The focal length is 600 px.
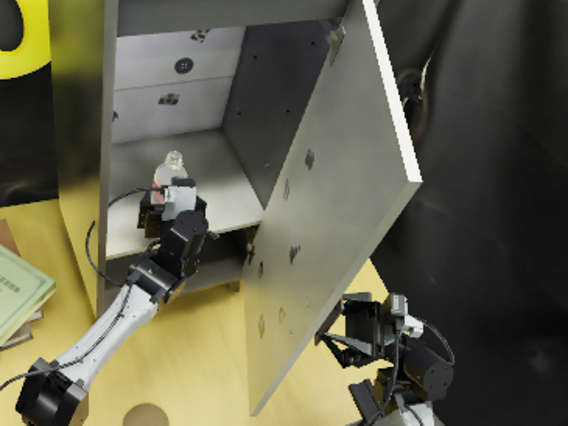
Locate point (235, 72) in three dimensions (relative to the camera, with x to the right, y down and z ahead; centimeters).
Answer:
(-10.5, -30.2, 130.2)

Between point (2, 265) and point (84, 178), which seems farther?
point (2, 265)

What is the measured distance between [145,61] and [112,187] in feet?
0.881

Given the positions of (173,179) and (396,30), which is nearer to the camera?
(173,179)

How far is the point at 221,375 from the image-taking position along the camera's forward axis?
4.654 ft

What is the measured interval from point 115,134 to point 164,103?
0.414 feet

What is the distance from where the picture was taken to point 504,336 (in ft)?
6.548

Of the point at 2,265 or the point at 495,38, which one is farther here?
the point at 495,38

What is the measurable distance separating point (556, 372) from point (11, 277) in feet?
5.188

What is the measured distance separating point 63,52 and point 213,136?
492 millimetres

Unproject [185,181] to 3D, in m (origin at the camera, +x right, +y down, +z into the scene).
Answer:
(-0.174, -0.056, 1.066)

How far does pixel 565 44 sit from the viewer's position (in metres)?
1.547

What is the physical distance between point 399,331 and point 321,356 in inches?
24.09

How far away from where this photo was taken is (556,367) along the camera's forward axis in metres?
1.876

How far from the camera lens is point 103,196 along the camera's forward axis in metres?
0.958

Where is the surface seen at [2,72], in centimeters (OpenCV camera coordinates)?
(-57.9, -28.9, 122.2)

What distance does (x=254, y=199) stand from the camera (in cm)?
133.1

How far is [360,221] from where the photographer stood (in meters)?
0.758

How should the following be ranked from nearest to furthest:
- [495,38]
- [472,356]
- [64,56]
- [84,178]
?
1. [64,56]
2. [84,178]
3. [495,38]
4. [472,356]

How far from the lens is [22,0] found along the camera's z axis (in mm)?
1132

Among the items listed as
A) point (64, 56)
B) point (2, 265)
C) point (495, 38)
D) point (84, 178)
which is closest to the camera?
point (64, 56)

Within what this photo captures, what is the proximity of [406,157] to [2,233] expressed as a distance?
1089mm

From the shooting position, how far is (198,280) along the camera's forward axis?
1399 millimetres
